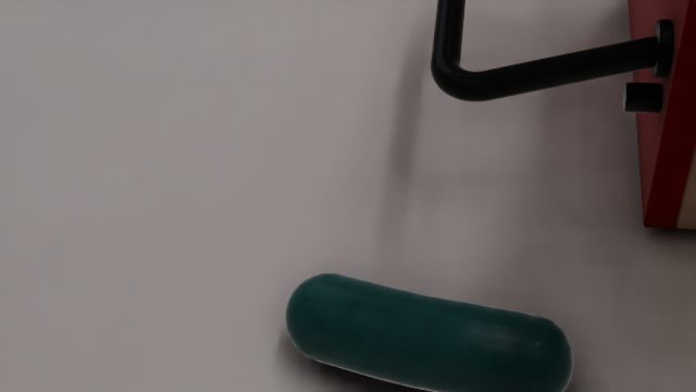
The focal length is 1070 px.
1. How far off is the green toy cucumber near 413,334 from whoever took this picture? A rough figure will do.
26 centimeters
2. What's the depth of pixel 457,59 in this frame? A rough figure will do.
29 centimeters
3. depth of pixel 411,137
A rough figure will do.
34 centimeters
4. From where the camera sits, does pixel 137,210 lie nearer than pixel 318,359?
no
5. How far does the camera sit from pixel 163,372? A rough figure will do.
29 centimeters
